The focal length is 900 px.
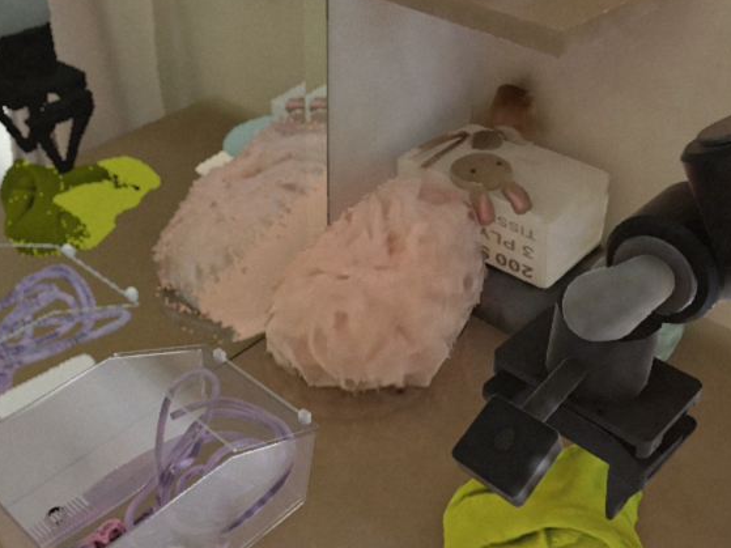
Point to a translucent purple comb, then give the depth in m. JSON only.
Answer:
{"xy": [123, 488], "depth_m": 0.623}

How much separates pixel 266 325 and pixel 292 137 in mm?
150

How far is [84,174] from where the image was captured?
570 mm

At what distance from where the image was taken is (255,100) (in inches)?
26.00

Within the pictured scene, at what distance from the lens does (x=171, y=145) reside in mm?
617

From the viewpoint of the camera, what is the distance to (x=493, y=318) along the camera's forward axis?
79.8 centimetres

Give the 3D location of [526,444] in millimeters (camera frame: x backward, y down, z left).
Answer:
(-461, 86, -81)

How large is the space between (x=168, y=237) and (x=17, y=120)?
0.523ft

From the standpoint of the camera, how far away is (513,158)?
32.10 inches

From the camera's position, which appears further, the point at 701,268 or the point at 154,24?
the point at 154,24

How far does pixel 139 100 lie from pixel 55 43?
75mm

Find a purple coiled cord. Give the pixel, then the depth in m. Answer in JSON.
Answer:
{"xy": [160, 500], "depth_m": 0.599}

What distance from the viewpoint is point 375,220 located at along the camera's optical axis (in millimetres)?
739

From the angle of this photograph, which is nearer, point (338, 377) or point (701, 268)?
point (701, 268)

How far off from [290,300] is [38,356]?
195 millimetres

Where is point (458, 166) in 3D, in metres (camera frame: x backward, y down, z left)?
(-0.780, -0.093, -0.080)

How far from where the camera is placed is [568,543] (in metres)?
0.57

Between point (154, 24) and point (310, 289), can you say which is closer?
point (154, 24)

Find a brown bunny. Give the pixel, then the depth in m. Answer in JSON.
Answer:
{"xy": [485, 165], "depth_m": 0.775}

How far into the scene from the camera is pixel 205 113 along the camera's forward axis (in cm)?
62.8
